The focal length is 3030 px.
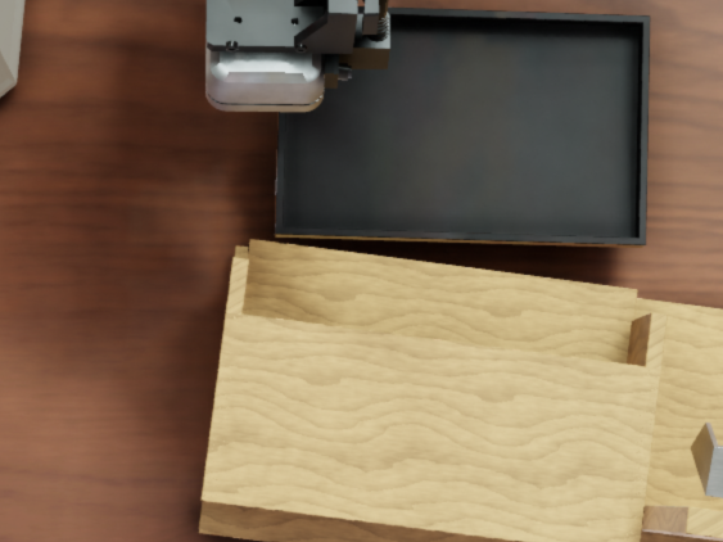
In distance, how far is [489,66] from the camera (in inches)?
46.72

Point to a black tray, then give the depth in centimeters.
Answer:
(453,80), 118.6 centimeters

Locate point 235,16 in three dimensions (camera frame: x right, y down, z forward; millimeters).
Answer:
(-44, -89, 1055)

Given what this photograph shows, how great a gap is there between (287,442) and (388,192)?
0.132 meters

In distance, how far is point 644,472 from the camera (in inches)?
43.34

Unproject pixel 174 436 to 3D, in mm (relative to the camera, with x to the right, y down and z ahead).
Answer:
(-74, 65, 1198)

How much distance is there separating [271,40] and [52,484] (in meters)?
0.236

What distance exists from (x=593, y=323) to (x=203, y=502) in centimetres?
16.9

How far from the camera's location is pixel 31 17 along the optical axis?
1.207m

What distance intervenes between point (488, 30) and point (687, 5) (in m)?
0.088

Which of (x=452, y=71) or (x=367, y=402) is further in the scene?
(x=452, y=71)

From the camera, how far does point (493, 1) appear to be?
47.90 inches

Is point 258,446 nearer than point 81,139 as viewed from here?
Yes

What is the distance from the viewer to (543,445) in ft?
3.608

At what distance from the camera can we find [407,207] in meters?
1.181

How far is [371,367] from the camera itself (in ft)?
3.606

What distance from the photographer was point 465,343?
110.1 centimetres
